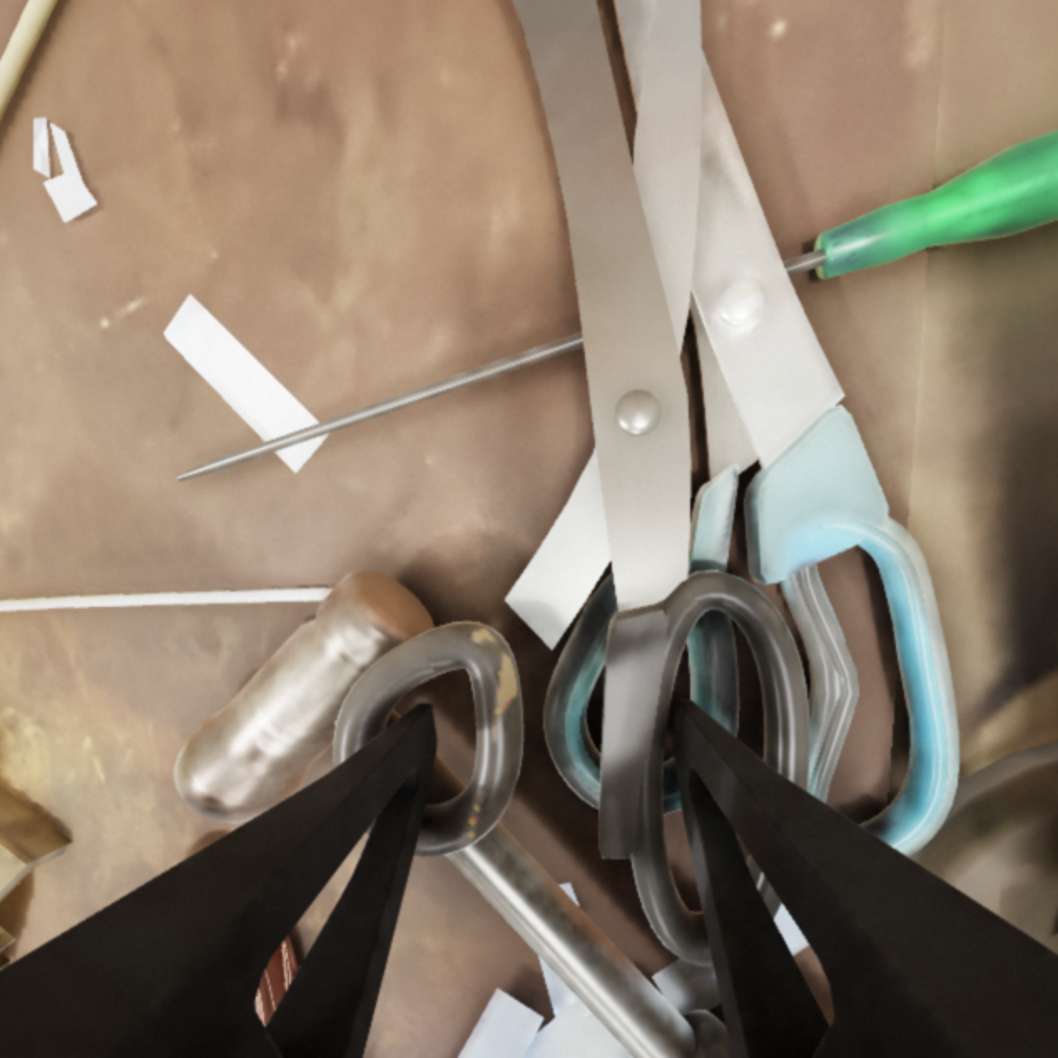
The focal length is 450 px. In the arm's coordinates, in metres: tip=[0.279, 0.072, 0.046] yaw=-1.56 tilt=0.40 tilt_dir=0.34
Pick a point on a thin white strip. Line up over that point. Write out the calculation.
Thin white strip: pixel (191, 595)
Spot straight below the gripper: (557, 712)
Error right in the picture ≈ -0.118 m
Error up in the picture ≈ 0.026 m
Picture right, in the arm's axes = (cos(yaw), sin(yaw)) = (cos(-1.56), sin(-1.56)) = (0.011, -1.000)
Picture up, in the arm's axes = (-sin(yaw), cos(yaw)) = (1.000, 0.011)
Move = error right * picture right + error up * picture up = -0.118 * (0.011, -1.000) + 0.026 * (1.000, 0.011) = (0.025, 0.118) m
New position = tip + move = (0.279, 0.072) + (0.025, 0.118) = (0.304, 0.190) m
Length of the move = sqrt(0.025^2 + 0.118^2) = 0.121 m
Lined up to begin with (within 0.02 m)? 0.121 >= 0.02, so no
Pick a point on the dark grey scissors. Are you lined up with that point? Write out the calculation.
Dark grey scissors: pixel (634, 341)
Spot straight below the gripper: (557, 712)
Error right in the picture ≈ 0.018 m
Error up in the picture ≈ 0.089 m
Picture right, in the arm's axes = (cos(yaw), sin(yaw)) = (cos(-1.56), sin(-1.56)) = (0.011, -1.000)
Picture up, in the arm's axes = (-sin(yaw), cos(yaw)) = (1.000, 0.011)
Move = error right * picture right + error up * picture up = 0.018 * (0.011, -1.000) + 0.089 * (1.000, 0.011) = (0.089, -0.017) m
New position = tip + move = (0.279, 0.072) + (0.089, -0.017) = (0.368, 0.055) m
Length of the move = sqrt(0.089^2 + (-0.017)^2) = 0.091 m
Lined up (within 0.02 m)? 0.091 >= 0.02, so no
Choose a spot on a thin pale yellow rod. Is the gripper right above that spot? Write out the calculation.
Thin pale yellow rod: pixel (30, 19)
Spot straight below the gripper: (557, 712)
Error right in the picture ≈ -0.161 m
Error up in the picture ≈ 0.197 m
Picture right, in the arm's axes = (cos(yaw), sin(yaw)) = (cos(-1.56), sin(-1.56)) = (0.011, -1.000)
Picture up, in the arm's axes = (-sin(yaw), cos(yaw)) = (1.000, 0.011)
Move = error right * picture right + error up * picture up = -0.161 * (0.011, -1.000) + 0.197 * (1.000, 0.011) = (0.195, 0.163) m
New position = tip + move = (0.279, 0.072) + (0.195, 0.163) = (0.474, 0.235) m
Length of the move = sqrt(0.195^2 + 0.163^2) = 0.254 m
Lined up (within 0.02 m)? 0.254 >= 0.02, so no
